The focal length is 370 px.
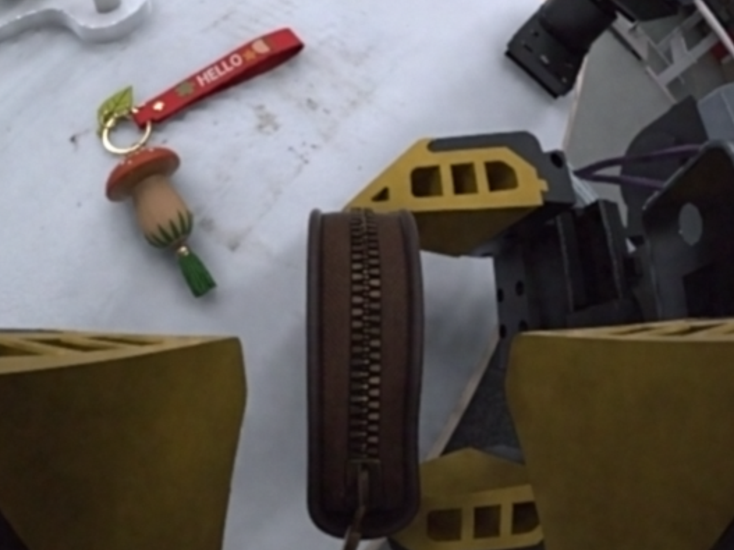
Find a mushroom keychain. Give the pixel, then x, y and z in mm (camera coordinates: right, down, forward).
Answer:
(141, 181), at (-99, -39, 140)

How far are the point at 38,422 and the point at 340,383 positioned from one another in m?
0.057

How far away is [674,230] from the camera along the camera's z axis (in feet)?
0.215

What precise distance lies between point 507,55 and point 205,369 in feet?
1.117

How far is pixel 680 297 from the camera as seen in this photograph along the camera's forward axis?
0.214ft

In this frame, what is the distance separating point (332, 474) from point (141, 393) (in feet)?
0.160

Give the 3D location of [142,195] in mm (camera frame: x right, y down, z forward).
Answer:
(-97, -33, 139)

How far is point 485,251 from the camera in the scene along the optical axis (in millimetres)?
153

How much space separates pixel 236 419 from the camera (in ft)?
0.208

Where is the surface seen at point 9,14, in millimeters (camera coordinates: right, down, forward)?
(-273, -188, 135)

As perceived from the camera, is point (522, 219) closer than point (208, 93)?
Yes

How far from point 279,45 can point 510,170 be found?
0.535ft

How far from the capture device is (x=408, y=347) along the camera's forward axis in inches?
2.91

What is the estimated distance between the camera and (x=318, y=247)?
0.080 meters

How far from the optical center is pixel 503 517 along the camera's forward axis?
84 mm

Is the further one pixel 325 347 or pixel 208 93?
pixel 208 93

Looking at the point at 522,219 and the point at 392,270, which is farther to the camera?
the point at 522,219

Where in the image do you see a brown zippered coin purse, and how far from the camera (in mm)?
(387, 369), 71 mm

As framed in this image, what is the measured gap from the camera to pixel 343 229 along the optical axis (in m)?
0.085
